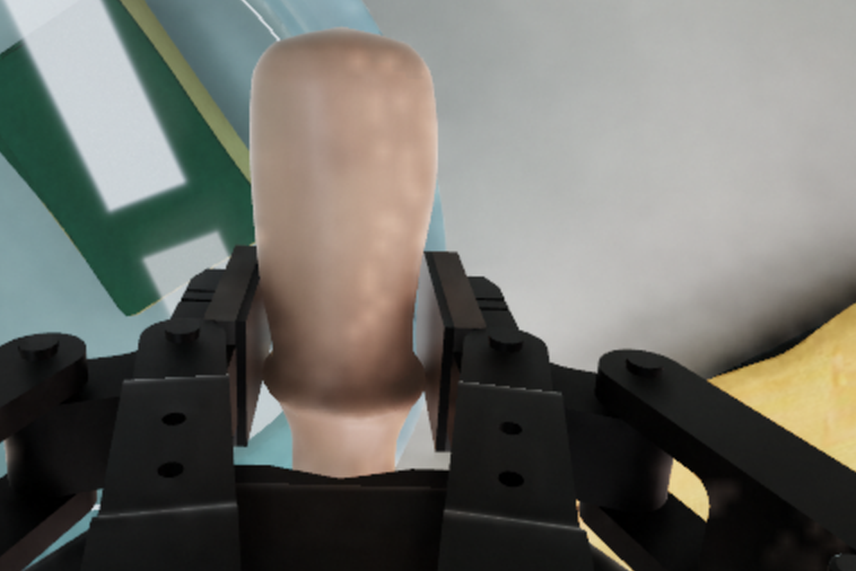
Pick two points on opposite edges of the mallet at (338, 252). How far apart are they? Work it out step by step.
True size ≈ 2.8 cm
Edge pixels: (256, 252), (423, 252)
Apparent size = 423 - 256 = 167 px
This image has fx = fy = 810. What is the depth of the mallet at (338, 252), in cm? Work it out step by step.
Depth = focal length · true size / apparent size = 810 · 2.8 / 167 = 13.6 cm
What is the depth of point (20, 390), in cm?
10.0
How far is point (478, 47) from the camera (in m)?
0.29
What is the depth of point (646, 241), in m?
0.31
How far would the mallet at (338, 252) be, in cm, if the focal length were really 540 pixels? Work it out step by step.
Depth = focal length · true size / apparent size = 540 · 2.8 / 167 = 9.1 cm
